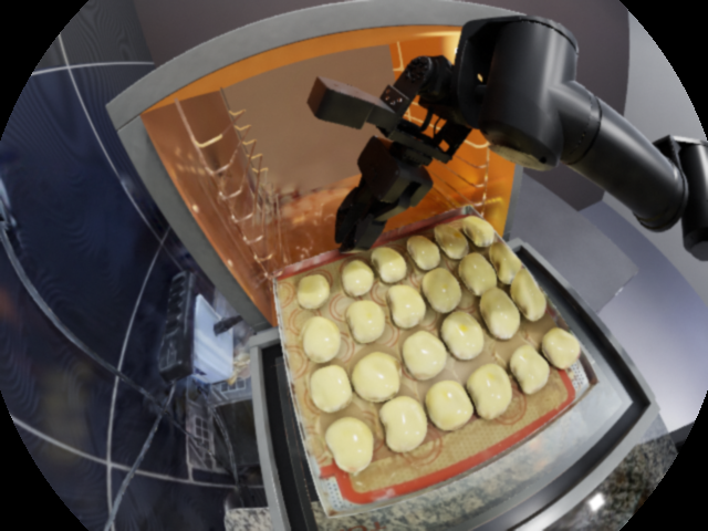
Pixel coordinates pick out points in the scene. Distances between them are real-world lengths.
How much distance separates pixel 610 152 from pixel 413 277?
0.949ft

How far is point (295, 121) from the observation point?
1.765ft

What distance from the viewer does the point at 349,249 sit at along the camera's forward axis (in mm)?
351

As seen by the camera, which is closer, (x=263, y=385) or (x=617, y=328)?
(x=263, y=385)

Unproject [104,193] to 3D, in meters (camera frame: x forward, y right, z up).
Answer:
(0.289, -0.437, 0.127)

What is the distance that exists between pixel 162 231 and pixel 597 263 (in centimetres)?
104.0

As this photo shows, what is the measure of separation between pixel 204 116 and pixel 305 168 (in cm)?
33.2

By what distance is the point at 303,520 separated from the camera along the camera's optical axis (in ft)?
0.602

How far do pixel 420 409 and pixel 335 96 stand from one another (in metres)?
0.299

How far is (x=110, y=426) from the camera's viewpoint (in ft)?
0.578

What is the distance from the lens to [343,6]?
14.9 centimetres

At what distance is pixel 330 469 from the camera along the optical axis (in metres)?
0.217

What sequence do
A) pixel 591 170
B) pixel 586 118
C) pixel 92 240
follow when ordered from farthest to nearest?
pixel 92 240, pixel 591 170, pixel 586 118

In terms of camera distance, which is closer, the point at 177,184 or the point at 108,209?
the point at 177,184

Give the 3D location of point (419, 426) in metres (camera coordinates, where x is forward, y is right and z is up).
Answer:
(0.219, 0.066, -0.161)

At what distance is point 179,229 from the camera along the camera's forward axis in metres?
0.250

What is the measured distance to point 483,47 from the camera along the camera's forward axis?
0.162 m

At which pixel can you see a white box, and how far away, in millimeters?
(216,372), 415 millimeters
